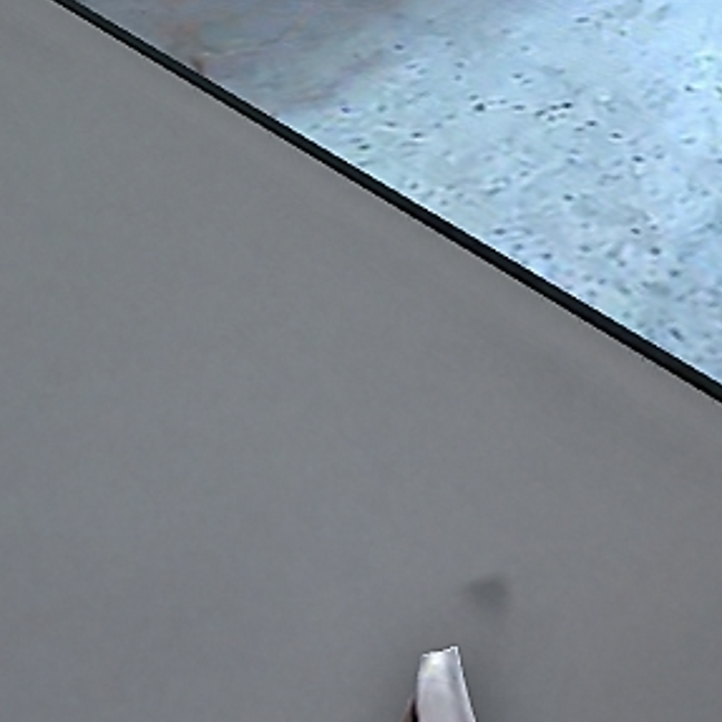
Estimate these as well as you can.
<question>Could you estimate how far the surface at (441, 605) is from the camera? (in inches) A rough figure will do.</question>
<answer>The surface at (441, 605) sits about 9 in away.</answer>
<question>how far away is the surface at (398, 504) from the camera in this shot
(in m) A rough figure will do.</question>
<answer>Somewhere near 0.26 m.</answer>
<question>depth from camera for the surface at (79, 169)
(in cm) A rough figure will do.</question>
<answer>The depth is 36 cm.</answer>
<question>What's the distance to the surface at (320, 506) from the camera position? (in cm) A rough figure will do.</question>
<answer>Looks like 26 cm.</answer>
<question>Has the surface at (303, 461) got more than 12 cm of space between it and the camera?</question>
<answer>yes</answer>
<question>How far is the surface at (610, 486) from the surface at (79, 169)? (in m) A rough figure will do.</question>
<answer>Roughly 0.19 m.</answer>
